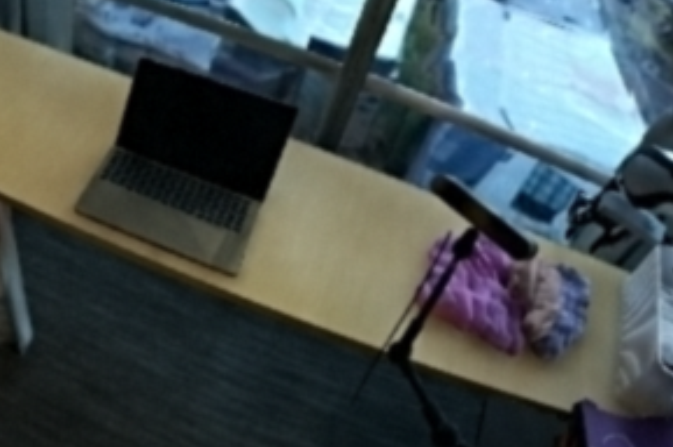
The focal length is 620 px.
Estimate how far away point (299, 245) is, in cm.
120.1
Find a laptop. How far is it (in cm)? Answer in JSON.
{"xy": [210, 192], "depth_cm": 123.1}
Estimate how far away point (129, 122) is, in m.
1.248
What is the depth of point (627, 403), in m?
1.054
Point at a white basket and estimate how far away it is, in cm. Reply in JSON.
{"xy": [643, 385], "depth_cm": 100.3}
